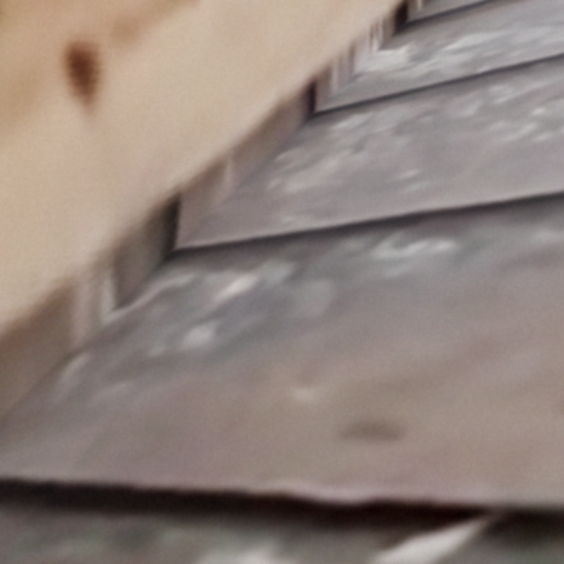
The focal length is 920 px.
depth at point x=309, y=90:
26.3 cm
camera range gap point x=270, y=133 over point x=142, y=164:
4.1 cm
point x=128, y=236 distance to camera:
19.8 cm
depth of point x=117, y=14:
20.3 cm
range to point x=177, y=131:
21.5 cm
